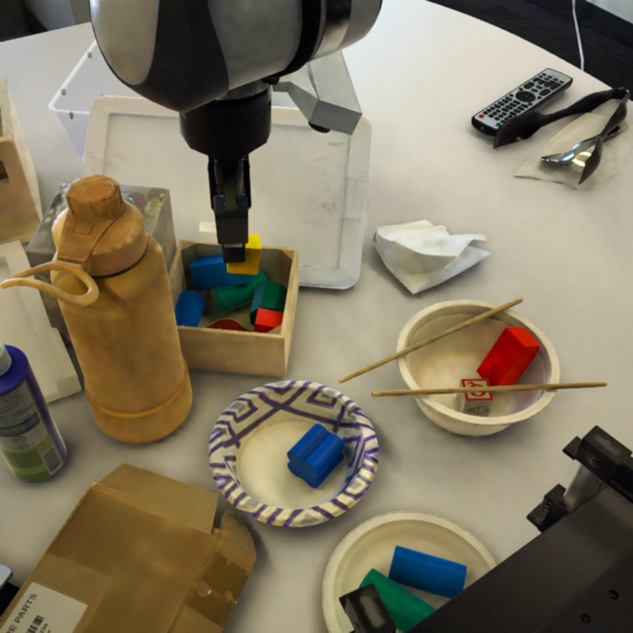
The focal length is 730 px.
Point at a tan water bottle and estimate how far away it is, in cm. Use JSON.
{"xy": [129, 375], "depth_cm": 61.9}
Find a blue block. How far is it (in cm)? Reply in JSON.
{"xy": [318, 444], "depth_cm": 65.6}
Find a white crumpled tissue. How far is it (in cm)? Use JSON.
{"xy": [412, 263], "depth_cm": 83.5}
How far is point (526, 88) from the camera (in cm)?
111.3
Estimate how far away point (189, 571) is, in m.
0.559
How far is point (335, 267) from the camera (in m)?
0.838
